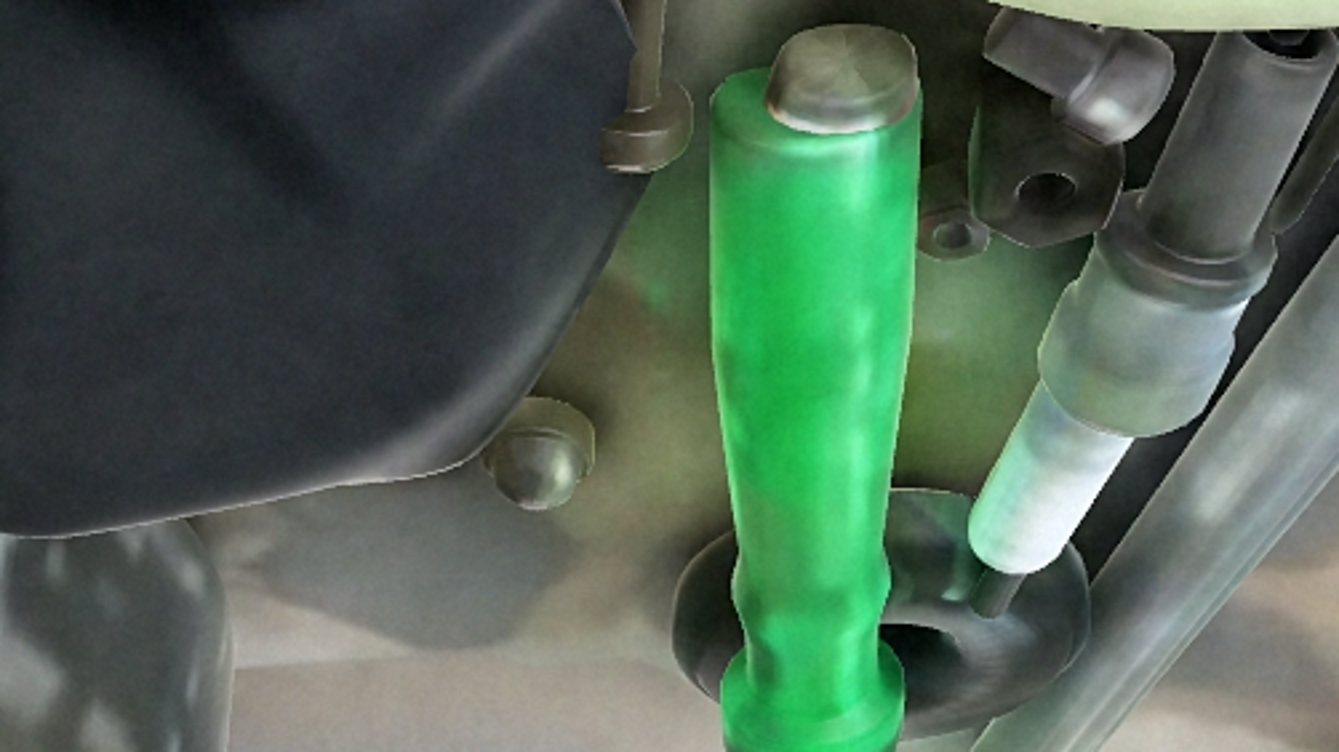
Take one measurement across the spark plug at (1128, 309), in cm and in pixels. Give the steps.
Physical size ≈ 1.5 cm
Endpoints: (1072, 281), (1229, 359)
Size in pixels = √((1229 - 1072)² + (359 - 281)²) = 175 px
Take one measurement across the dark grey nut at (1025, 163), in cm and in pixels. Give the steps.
Physical size ≈ 1.2 cm
Endpoints: (971, 136), (1114, 208)
Size in pixels = √((1114 - 971)² + (208 - 136)²) = 160 px
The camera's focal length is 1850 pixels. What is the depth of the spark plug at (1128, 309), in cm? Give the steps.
Depth = focal length · physical size / size in pixels = 1850 · 1.5 / 175 = 15.9 cm
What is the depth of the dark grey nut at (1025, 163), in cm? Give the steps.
Depth = focal length · physical size / size in pixels = 1850 · 1.2 / 160 = 13.9 cm
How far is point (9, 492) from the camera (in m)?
0.125
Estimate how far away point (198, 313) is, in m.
0.111
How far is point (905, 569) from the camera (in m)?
0.186
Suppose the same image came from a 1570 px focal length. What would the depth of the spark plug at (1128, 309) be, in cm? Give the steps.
Depth = focal length · physical size / size in pixels = 1570 · 1.5 / 175 = 13.5 cm
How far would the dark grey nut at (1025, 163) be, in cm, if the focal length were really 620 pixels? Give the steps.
Depth = focal length · physical size / size in pixels = 620 · 1.2 / 160 = 4.7 cm
